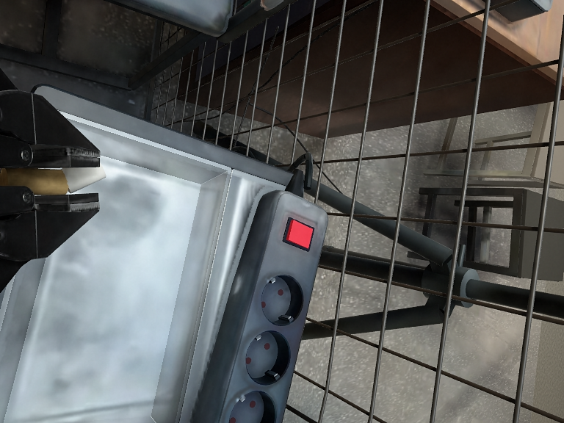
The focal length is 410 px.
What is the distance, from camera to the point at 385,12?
550 mm

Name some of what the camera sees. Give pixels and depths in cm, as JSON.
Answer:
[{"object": "dark grey power strip", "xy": [264, 371], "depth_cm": 32.4}, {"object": "blue-grey bench", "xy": [181, 15], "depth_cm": 58.7}, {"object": "black wire mesh fence", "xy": [476, 92], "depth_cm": 31.5}]

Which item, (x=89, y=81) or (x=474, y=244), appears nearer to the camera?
(x=89, y=81)

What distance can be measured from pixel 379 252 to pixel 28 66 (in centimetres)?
124.5

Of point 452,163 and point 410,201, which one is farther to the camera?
point 452,163

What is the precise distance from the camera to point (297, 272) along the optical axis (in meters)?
0.331

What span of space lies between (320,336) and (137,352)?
569mm

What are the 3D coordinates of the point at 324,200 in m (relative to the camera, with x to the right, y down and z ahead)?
(0.086, -0.021, 0.826)

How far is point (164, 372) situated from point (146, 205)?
126mm

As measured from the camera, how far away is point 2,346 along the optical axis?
244 mm

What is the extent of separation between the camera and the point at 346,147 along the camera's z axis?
145.1 cm

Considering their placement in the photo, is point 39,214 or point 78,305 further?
point 78,305

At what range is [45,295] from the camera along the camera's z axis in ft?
0.866

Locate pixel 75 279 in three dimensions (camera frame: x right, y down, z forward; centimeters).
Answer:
(-13.7, 4.5, 27.4)

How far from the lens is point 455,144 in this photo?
6.062ft

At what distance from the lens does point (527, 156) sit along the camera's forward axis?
4.527 ft

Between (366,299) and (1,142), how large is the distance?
1541mm

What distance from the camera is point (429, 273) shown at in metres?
0.709
